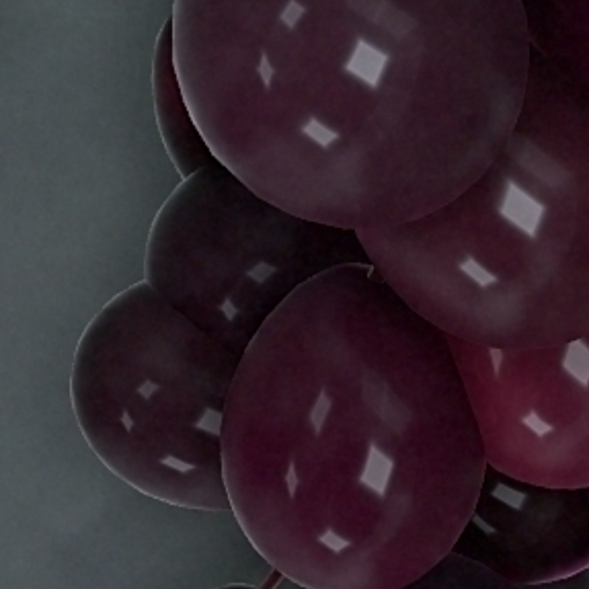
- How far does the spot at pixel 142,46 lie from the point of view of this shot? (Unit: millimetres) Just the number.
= 119
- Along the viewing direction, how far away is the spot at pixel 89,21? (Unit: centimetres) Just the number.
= 11.7
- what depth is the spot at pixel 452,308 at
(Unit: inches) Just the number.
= 3.3
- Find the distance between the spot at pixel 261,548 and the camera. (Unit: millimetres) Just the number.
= 96
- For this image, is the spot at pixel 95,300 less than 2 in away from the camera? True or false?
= false
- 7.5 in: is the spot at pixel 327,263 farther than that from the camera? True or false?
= false
